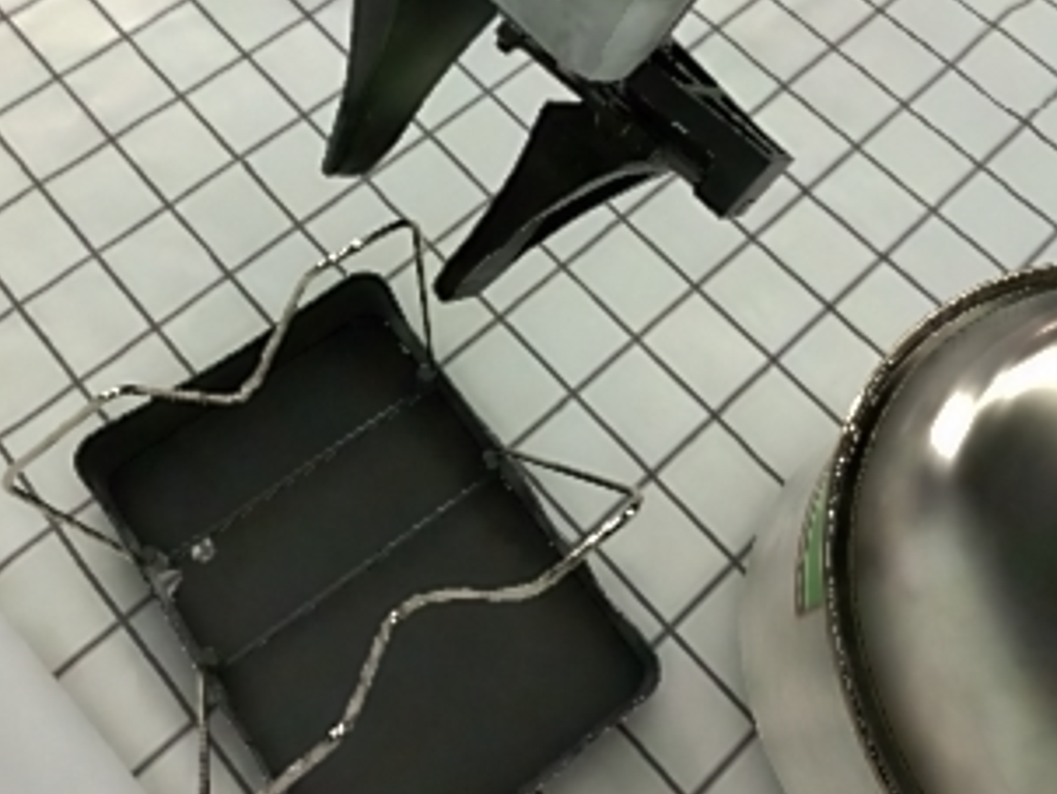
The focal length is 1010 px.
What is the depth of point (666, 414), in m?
0.435
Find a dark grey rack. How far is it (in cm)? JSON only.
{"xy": [484, 676], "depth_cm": 38.4}
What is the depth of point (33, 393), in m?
0.426
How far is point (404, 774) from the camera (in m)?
0.368
